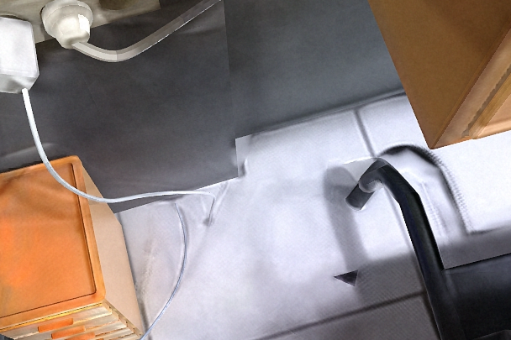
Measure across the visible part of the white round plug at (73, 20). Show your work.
Actual span ≈ 3.6 cm
Endpoints: (45, 30), (92, 14)
Apparent span = sqrt((92 - 45)^2 + (30 - 14)^2) = 50 px
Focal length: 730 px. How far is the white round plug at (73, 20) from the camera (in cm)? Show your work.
Depth = focal length * actual span / apparent span = 730 * 3.6 / 50 = 52.6 cm
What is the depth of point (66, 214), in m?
0.809
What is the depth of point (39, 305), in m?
0.774
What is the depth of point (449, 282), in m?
0.822
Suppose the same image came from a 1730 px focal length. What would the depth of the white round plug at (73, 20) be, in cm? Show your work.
Depth = focal length * actual span / apparent span = 1730 * 3.6 / 50 = 124.6 cm
